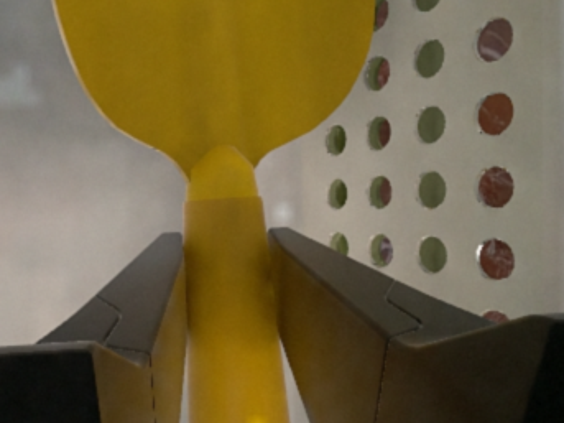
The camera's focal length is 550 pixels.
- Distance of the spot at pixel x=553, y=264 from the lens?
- 110 mm.
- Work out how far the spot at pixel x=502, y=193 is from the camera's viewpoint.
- 329 mm.
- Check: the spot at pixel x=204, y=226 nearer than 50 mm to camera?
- No.
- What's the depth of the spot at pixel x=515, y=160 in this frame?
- 116 mm.
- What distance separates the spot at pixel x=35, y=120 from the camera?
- 132 mm.
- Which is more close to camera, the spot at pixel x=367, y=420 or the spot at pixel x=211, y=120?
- The spot at pixel x=367, y=420.
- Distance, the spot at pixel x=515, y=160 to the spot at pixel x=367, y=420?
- 67 mm.
